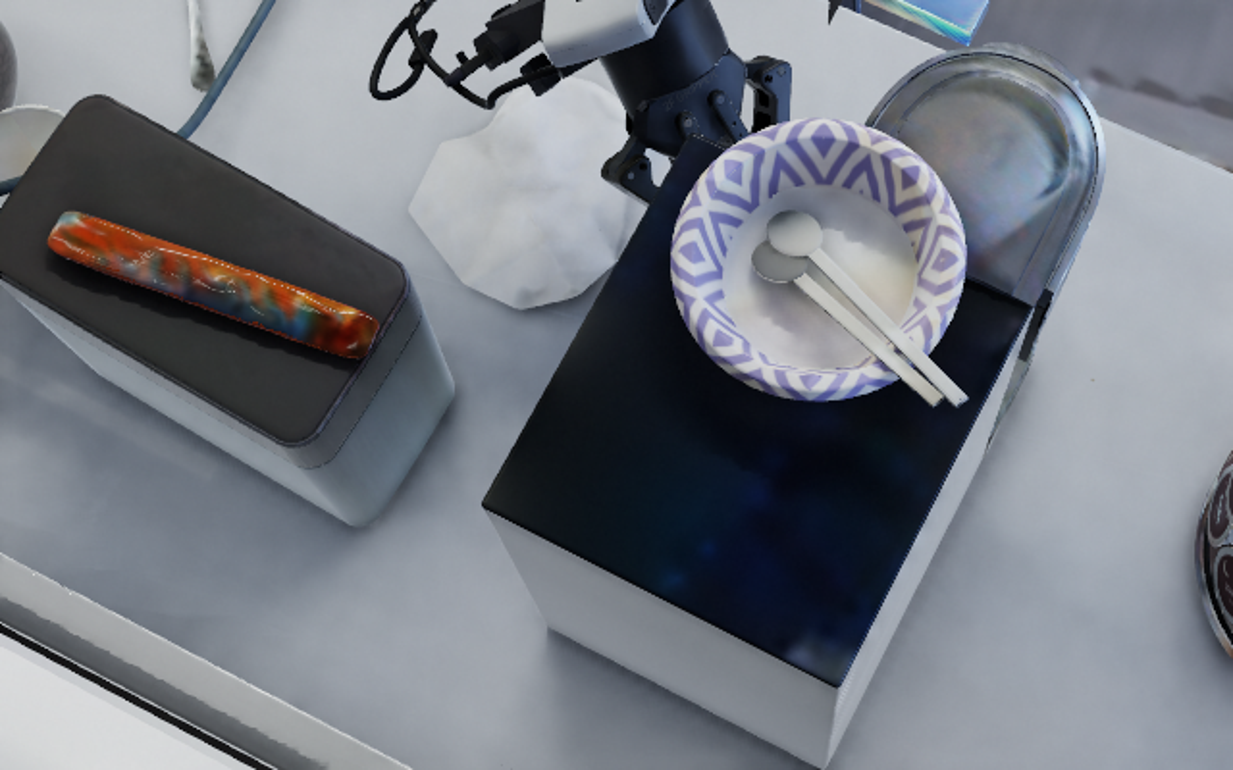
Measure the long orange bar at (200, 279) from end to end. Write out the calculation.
Physical span ≈ 20.2 cm
Opposite edges: (54, 227), (373, 341)
Span in pixels = √((373 − 54)² + (341 − 227)²) = 339 px
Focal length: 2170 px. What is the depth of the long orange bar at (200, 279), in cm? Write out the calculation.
Distance = focal length × physical span ÷ span in pixels = 2170 × 20.2 ÷ 339 = 129.3 cm
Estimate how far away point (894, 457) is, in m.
1.081
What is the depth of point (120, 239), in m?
1.254
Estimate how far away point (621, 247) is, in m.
1.472
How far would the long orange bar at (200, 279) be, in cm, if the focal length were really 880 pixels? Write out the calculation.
Distance = focal length × physical span ÷ span in pixels = 880 × 20.2 ÷ 339 = 52.4 cm
